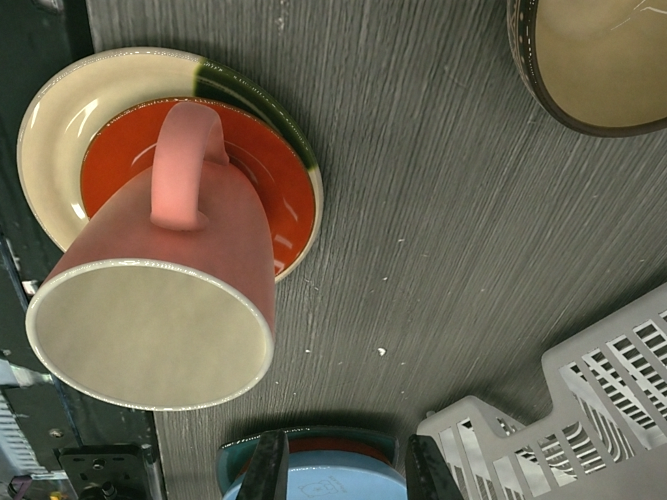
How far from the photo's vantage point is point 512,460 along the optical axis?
30.4cm

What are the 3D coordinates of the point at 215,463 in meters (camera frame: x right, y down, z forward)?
(-0.113, 0.206, 0.385)

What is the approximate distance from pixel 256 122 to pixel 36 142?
10.4 cm

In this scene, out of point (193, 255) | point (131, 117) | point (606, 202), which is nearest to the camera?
point (193, 255)

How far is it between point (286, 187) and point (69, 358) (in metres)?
0.126

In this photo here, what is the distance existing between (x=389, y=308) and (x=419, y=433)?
15.6 centimetres

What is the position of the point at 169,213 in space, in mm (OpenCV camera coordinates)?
(-51, -11, 123)

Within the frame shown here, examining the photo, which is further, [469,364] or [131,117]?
[469,364]

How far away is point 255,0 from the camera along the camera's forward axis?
177 mm

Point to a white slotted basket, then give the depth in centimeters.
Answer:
(492, 444), 32.2 centimeters

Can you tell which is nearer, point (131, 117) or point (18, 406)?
point (131, 117)

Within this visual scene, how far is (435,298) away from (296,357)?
12.4cm

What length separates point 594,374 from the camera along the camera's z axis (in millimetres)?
389

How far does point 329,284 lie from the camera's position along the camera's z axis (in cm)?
28.5

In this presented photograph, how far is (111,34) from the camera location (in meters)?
0.180

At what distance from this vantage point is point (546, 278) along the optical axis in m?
0.302

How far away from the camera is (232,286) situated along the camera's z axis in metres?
0.128

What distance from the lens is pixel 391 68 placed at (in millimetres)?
199
